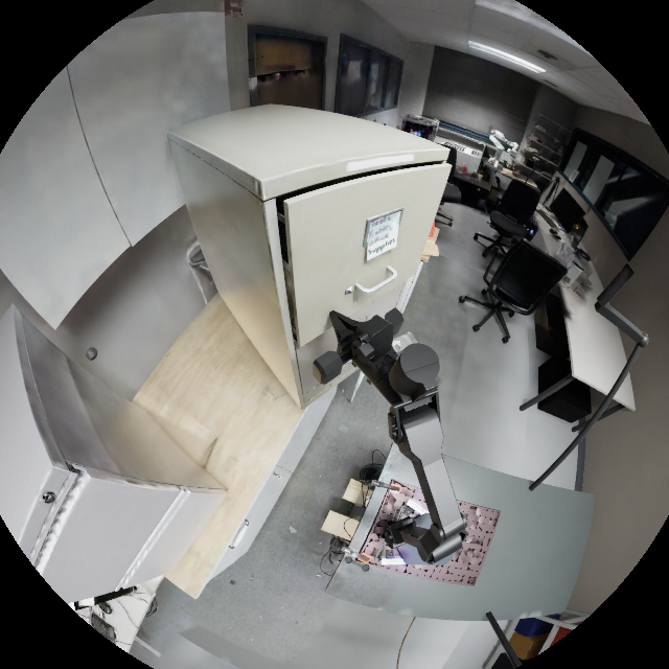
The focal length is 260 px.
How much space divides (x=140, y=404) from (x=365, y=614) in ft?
5.863

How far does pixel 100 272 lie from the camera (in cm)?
57.5

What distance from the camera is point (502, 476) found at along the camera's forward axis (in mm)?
746

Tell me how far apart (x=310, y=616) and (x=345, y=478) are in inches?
40.76

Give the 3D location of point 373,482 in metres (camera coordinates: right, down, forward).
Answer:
(0.120, 0.453, 0.709)

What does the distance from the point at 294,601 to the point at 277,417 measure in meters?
1.389

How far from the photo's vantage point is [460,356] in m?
2.051

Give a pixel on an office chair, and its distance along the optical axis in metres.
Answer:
(527,269), 1.586 metres

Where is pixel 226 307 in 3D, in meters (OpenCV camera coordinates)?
(-0.485, -0.120, 1.103)

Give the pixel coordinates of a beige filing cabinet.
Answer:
[289, 322]

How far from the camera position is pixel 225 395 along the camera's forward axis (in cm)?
88.3

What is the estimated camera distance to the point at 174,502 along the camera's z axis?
394mm

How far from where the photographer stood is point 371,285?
520mm

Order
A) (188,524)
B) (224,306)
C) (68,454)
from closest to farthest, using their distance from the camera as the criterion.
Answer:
1. (68,454)
2. (188,524)
3. (224,306)

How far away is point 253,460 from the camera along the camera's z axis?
76.6 centimetres

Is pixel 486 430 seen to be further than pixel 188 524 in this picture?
Yes

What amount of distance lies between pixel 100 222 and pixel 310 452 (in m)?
1.645

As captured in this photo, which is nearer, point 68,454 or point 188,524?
point 68,454

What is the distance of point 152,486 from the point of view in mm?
320
